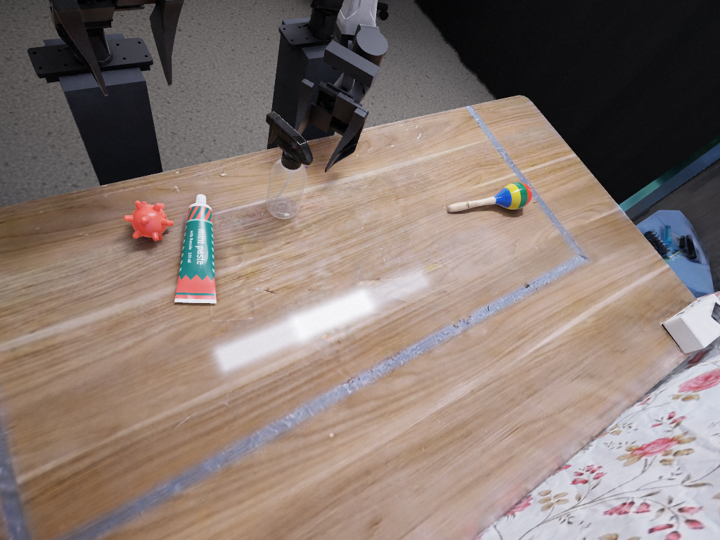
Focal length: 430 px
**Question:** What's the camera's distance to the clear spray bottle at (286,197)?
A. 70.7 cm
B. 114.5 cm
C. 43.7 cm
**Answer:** A. 70.7 cm

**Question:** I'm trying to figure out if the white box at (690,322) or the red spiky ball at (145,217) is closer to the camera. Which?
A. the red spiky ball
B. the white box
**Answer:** A. the red spiky ball

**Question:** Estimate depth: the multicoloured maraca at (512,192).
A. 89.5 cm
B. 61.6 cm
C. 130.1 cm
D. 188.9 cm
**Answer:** A. 89.5 cm

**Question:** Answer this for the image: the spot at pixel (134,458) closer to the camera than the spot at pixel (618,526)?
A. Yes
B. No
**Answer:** B. No

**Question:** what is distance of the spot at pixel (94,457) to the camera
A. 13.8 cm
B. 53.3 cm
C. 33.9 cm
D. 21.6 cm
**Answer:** B. 53.3 cm

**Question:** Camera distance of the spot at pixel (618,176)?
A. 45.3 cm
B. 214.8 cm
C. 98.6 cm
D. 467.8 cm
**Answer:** B. 214.8 cm

